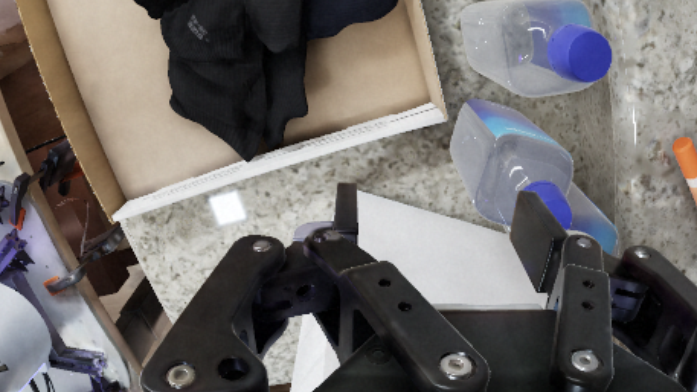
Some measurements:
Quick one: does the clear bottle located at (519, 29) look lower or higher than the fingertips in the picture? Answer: higher
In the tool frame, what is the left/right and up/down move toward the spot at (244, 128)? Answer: left by 12.6 cm / down by 3.0 cm
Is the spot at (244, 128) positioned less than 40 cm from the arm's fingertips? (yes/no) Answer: yes
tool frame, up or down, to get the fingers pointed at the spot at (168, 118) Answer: down
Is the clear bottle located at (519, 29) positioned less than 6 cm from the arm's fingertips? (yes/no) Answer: no
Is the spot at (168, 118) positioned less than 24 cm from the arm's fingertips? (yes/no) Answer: no
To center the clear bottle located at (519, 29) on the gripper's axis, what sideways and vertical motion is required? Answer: right by 5.9 cm / up by 6.2 cm
